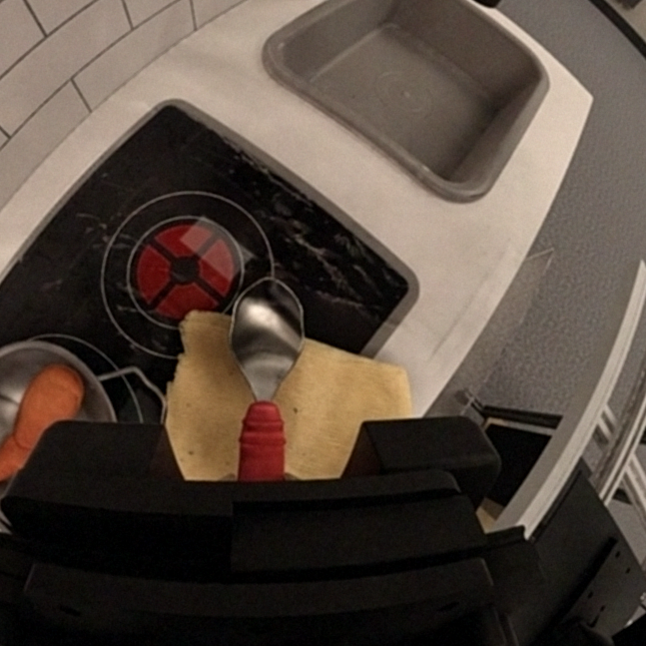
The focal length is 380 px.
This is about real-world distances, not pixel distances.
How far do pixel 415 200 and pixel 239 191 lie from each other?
10.4 cm

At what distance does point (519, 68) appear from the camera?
0.286 metres

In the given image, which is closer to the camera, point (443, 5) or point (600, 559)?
point (600, 559)

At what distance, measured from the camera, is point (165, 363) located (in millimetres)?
176

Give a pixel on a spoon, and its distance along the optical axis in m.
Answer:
(261, 458), 0.143 m

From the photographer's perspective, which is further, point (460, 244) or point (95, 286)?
point (460, 244)

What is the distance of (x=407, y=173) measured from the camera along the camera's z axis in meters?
0.219

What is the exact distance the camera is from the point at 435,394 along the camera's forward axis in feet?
0.678

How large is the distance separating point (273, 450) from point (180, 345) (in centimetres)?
7.3

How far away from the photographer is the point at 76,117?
0.179m

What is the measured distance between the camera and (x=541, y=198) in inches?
9.59

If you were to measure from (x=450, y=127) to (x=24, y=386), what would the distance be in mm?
386

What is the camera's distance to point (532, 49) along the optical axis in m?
0.278

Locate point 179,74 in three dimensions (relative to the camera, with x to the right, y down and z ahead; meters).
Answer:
(-0.086, -0.168, 0.202)

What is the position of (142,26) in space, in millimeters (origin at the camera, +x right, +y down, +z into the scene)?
(-100, -189, 167)

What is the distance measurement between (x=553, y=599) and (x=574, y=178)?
4.484 feet

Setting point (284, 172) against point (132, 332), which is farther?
point (284, 172)

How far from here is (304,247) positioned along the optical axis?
0.197 metres
